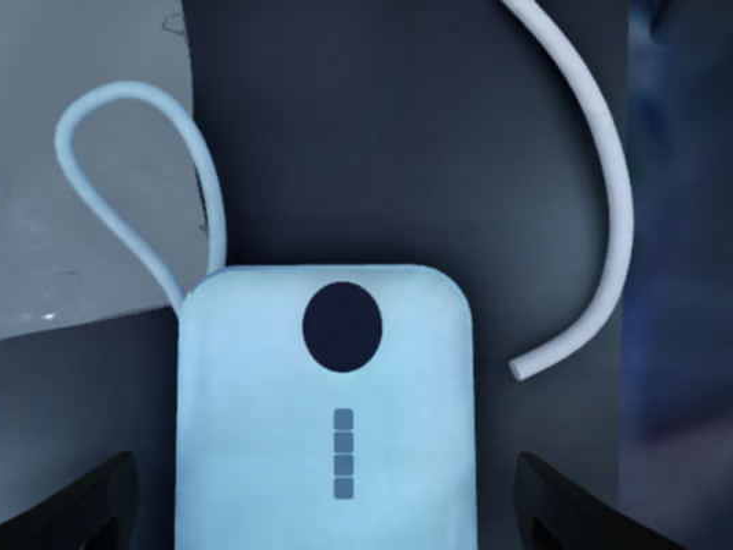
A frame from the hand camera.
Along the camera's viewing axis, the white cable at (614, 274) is 174 millimeters out.
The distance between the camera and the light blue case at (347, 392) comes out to 147 millimeters.
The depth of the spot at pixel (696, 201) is 185 millimeters.
